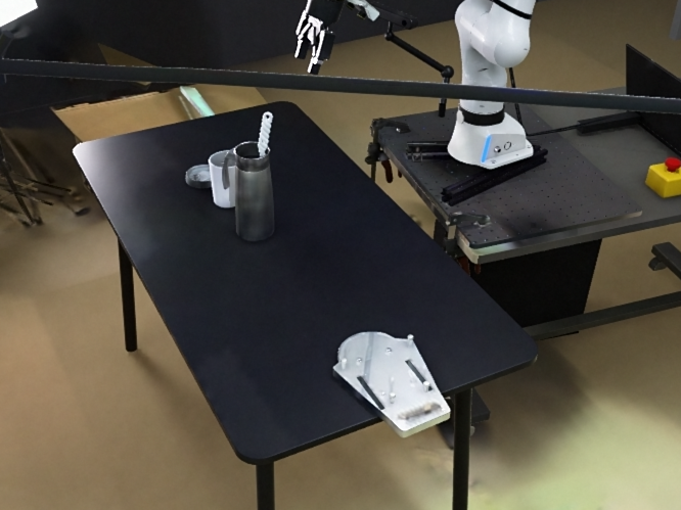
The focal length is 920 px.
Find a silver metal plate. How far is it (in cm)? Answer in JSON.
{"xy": [396, 365], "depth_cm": 186.7}
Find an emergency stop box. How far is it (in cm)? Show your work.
Pixel: (672, 176)
Opposite edges: (656, 164), (680, 195)
Apparent span = √((680 - 656)² + (195 - 164)²) = 39 px
Actual span ≈ 10.1 cm
Distance from the camera = focal length × actual span / apparent span = 920 × 10.1 / 39 = 238.3 cm
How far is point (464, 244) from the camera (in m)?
2.203
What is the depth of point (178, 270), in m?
2.138
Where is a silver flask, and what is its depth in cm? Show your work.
Pixel: (256, 177)
Opposite edges: (244, 143), (251, 241)
Apparent span = √((251 - 244)² + (241 - 143)²) = 98 px
Actual span ≈ 23.9 cm
Distance from the camera = focal length × actual span / apparent span = 920 × 23.9 / 98 = 224.4 cm
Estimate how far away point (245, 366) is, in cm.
188.4
